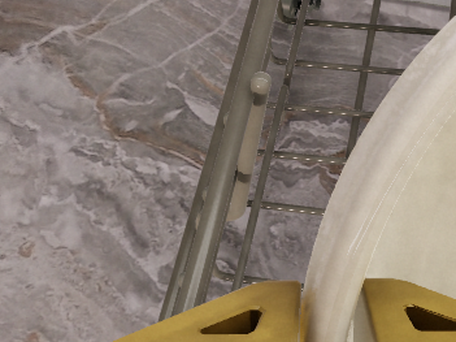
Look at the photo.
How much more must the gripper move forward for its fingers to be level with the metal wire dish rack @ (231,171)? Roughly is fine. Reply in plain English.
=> The metal wire dish rack is 8 centimeters ahead.
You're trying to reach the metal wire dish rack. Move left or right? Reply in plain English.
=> It's left for the metal wire dish rack.
